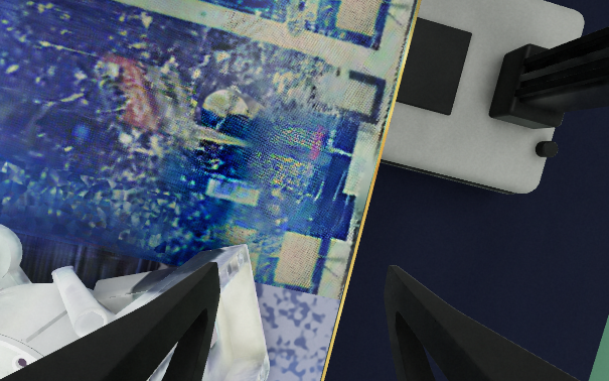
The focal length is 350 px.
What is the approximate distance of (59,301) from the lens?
0.20 metres

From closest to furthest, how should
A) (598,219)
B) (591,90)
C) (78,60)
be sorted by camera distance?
(78,60)
(591,90)
(598,219)

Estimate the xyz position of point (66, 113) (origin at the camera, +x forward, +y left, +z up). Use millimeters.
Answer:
(250, 171, 56)

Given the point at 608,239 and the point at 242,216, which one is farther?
the point at 608,239

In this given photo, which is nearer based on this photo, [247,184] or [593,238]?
[247,184]

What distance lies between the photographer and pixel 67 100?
24.9 centimetres

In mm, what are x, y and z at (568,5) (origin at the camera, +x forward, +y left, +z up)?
(977, -781, 547)

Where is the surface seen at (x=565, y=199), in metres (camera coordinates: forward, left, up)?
(1.049, -0.808, -0.026)

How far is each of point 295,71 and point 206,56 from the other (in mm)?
65

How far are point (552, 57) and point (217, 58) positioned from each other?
27.49 inches

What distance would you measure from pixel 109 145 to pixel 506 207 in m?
1.10

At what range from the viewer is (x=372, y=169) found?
26.6 cm

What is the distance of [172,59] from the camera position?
24.9 centimetres

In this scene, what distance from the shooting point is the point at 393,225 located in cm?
103.4

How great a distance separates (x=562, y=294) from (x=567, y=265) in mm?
95

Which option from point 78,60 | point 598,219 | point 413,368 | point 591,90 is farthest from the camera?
point 598,219

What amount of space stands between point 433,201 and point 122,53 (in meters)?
0.95

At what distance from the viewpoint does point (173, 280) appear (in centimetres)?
20.5

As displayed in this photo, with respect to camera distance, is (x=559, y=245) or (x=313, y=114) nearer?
(x=313, y=114)

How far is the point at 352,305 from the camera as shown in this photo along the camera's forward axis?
1058 millimetres

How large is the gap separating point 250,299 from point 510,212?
103.0 cm

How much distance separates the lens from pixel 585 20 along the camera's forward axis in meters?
0.98

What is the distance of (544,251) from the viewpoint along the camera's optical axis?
1067 millimetres
